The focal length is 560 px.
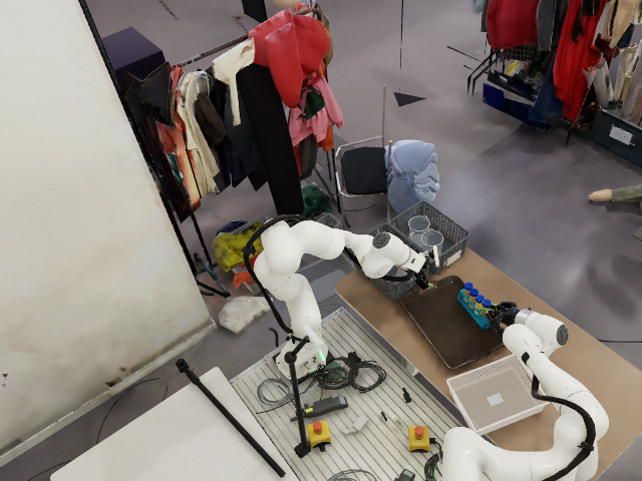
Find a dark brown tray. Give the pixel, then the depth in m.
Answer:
[462, 336], 2.226 m

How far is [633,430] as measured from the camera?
190.6 cm

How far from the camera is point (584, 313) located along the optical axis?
3278 mm

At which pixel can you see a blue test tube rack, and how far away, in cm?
[484,321], 220.6 cm

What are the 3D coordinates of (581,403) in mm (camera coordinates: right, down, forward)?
(759, 475, 1642)

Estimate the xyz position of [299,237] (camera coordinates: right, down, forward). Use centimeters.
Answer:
(-7.1, -0.8, 186.3)

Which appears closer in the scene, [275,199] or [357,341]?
[357,341]

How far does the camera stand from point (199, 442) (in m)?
2.05

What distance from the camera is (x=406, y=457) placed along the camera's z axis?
2058 mm

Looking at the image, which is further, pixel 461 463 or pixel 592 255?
pixel 592 255

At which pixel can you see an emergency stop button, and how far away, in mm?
(319,439), 2080 mm

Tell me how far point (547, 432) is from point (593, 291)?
1716mm

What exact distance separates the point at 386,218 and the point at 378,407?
196.4cm

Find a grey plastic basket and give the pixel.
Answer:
[450, 256]

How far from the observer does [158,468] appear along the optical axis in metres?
2.00

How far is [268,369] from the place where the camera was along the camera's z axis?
2.38 m

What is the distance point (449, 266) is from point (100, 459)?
5.217 feet

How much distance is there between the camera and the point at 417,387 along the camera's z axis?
225.0 cm

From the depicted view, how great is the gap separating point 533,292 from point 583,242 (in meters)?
0.56

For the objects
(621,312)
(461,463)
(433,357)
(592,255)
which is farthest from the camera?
(592,255)

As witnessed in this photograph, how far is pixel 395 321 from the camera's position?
231.4 centimetres

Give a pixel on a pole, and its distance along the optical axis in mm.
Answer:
(192, 376), 2206 mm

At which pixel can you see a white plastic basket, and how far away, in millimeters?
(496, 389), 2058 millimeters
